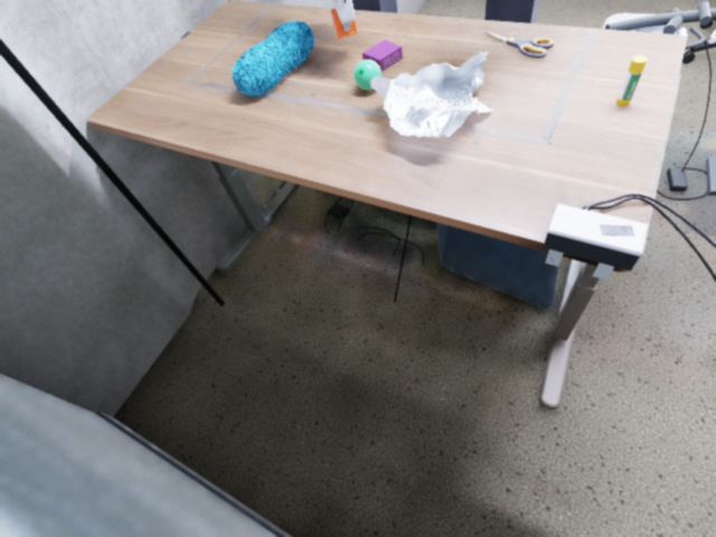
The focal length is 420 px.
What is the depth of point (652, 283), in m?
1.59
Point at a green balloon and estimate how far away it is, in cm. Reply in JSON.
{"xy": [363, 74], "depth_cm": 105.8}
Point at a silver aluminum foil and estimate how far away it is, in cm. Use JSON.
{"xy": [413, 101], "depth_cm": 100.3}
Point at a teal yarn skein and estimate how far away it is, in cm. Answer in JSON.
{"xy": [258, 79], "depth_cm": 112.5}
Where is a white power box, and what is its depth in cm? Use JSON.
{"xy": [578, 236], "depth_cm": 70.5}
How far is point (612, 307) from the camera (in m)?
1.56
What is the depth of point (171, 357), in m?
1.75
